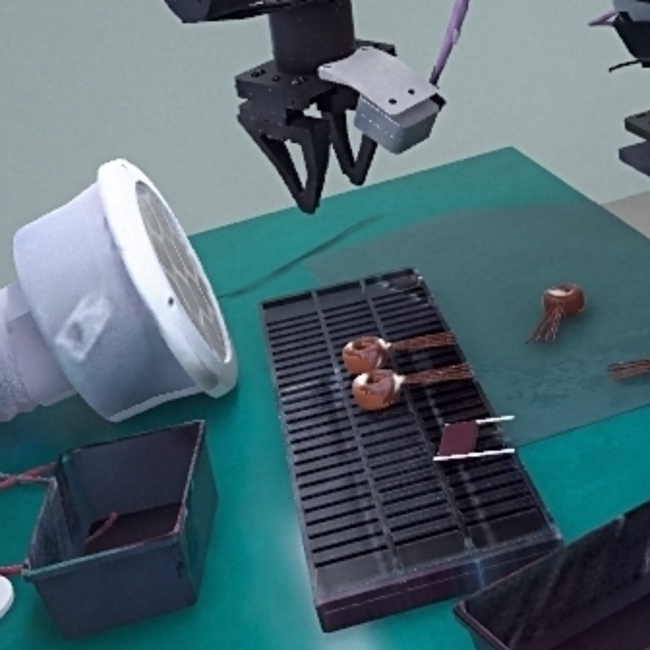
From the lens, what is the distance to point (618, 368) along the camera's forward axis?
867 millimetres

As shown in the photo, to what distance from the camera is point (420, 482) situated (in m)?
0.780

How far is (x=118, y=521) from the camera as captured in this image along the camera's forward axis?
2.780ft

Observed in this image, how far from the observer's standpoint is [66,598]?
72.4 centimetres

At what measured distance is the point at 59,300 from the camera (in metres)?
0.915

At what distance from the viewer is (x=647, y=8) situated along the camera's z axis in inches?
42.68

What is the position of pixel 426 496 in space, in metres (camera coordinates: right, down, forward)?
(0.062, 0.104, 0.764)

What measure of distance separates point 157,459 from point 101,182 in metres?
0.215

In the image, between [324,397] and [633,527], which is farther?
[324,397]

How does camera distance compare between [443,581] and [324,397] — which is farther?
[324,397]

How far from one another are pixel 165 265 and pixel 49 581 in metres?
0.300

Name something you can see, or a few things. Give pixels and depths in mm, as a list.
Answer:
- black box (612, 647): 614 mm
- white fume extractor (89, 320): 912 mm

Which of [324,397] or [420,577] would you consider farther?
[324,397]

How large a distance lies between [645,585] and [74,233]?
0.488 meters

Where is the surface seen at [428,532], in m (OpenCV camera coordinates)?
(0.059, 0.119, 0.721)

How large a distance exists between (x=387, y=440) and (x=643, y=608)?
0.245 metres

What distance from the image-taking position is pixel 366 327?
1.019 m

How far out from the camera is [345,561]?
72.0 cm
